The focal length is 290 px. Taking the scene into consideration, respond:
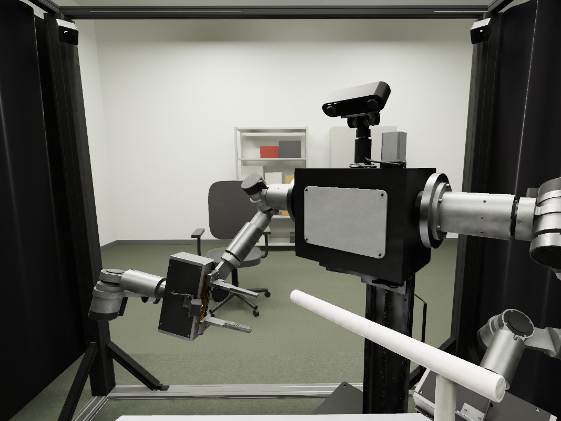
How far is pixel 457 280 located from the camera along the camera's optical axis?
144.8 centimetres

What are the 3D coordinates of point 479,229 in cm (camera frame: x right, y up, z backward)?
(36.1, -3.5, -49.1)

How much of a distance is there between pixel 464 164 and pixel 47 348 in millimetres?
2165

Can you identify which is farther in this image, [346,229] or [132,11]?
[132,11]

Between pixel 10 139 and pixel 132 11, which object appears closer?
pixel 10 139

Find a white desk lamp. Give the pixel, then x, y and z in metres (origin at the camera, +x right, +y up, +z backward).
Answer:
(446,386), at (0.187, -0.196, -0.308)

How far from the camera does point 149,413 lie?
4.998 feet

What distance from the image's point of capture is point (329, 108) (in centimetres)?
65.3

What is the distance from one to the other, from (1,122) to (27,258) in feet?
1.804

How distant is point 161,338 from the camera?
2.183 meters

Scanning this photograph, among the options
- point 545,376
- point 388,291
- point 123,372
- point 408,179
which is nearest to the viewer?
point 408,179

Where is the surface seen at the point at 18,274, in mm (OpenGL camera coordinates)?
(-1053, -261, -1250)

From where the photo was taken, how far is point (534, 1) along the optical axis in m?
1.086

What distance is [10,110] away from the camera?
1.248m

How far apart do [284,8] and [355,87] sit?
3.072ft

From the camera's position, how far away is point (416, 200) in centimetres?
56.8

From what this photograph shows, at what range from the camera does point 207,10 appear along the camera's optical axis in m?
1.321

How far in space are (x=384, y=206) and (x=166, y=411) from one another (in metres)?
1.628
